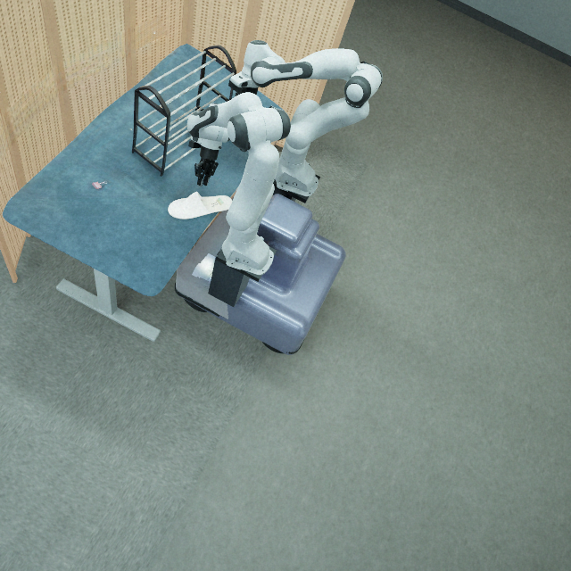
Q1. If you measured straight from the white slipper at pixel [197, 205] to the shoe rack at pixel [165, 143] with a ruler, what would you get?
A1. 0.29 m

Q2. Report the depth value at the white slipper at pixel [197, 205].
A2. 2.48 m

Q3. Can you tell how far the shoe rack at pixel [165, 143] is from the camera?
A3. 2.36 m

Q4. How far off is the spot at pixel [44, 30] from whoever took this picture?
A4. 2.46 m

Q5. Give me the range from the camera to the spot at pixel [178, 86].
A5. 2.84 m

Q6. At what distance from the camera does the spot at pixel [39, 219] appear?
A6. 2.31 m

